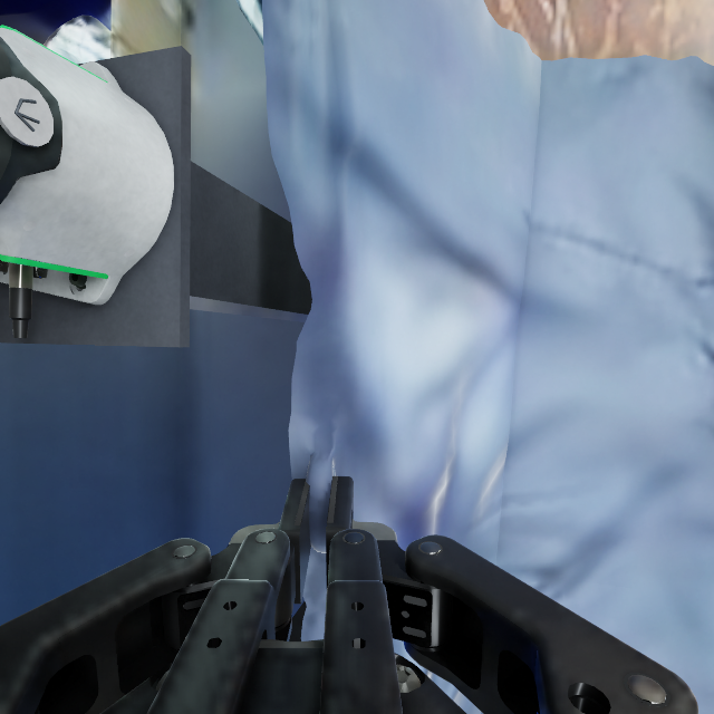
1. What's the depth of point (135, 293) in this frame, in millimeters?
Roughly 367 millimeters from the viewpoint.
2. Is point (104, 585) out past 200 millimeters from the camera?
Nope
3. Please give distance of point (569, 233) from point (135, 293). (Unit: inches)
The distance is about 12.3 inches.
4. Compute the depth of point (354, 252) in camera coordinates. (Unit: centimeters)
Point (354, 252) sits about 17.7 centimeters away.
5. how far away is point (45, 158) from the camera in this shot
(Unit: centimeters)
It's roughly 26.8 centimeters from the lens.
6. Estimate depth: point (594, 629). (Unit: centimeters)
About 8.5 centimeters.
